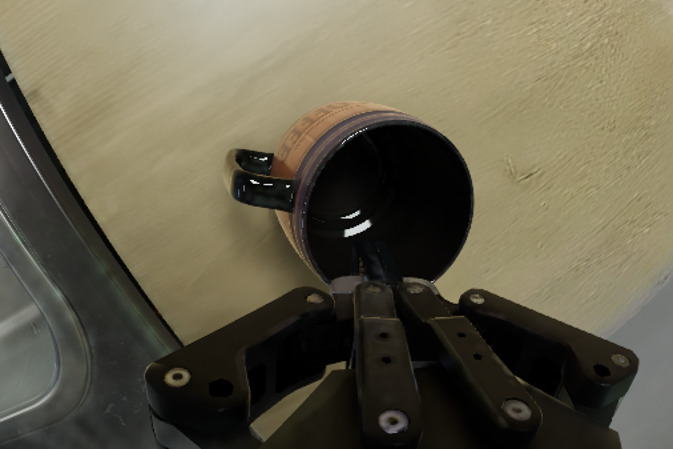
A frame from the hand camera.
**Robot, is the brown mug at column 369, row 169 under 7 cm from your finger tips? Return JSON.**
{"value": false}

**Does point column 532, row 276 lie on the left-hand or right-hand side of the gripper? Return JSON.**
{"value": "right"}

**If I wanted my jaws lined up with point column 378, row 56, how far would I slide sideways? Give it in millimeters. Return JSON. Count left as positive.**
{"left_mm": -28}

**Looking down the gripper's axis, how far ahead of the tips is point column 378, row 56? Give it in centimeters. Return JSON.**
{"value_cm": 13.3}

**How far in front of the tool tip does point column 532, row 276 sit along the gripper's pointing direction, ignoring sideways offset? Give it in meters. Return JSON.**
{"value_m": 0.154}

